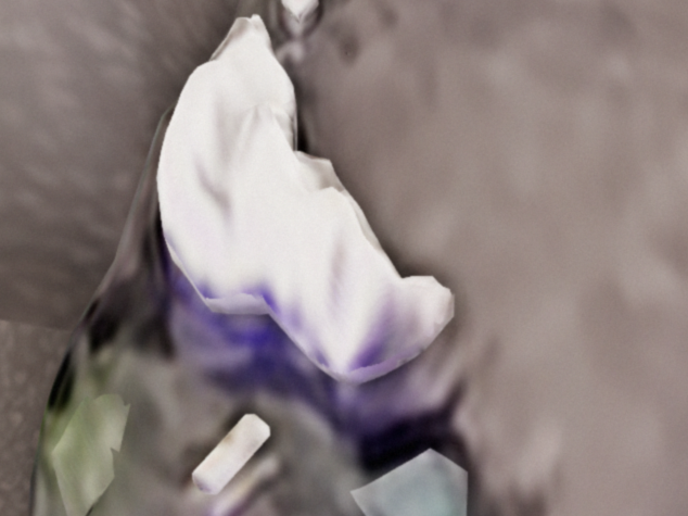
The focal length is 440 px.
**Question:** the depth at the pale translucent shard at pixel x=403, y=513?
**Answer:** 4 in

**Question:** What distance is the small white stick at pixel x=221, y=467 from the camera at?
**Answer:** 4 in

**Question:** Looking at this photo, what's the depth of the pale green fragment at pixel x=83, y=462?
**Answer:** 4 in

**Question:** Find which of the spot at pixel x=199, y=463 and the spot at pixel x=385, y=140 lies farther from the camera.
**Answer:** the spot at pixel x=385, y=140

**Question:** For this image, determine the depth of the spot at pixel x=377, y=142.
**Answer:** 5 in

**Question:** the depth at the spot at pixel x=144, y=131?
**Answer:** 5 in

